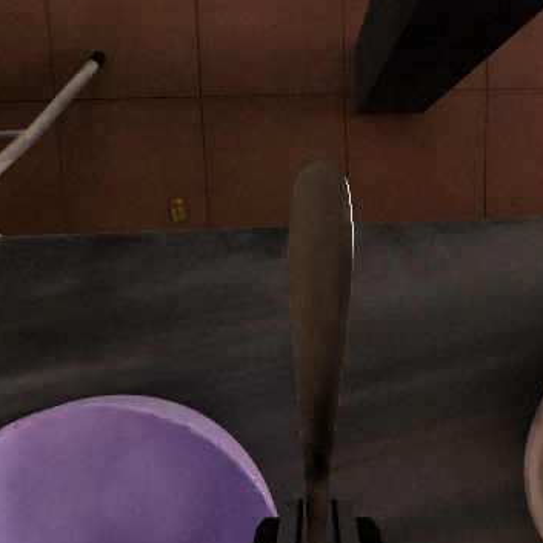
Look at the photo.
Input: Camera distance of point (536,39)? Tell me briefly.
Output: Depth: 91.6 cm.
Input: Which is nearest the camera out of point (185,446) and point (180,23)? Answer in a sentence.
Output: Point (185,446) is nearer.
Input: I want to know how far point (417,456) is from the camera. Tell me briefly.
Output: About 25.4 cm.
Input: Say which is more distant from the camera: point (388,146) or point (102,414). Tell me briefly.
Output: Looks like point (388,146).
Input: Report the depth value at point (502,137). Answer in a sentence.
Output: The depth is 94.3 cm.
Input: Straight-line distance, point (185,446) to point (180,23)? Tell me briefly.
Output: Estimated: 94.0 cm.
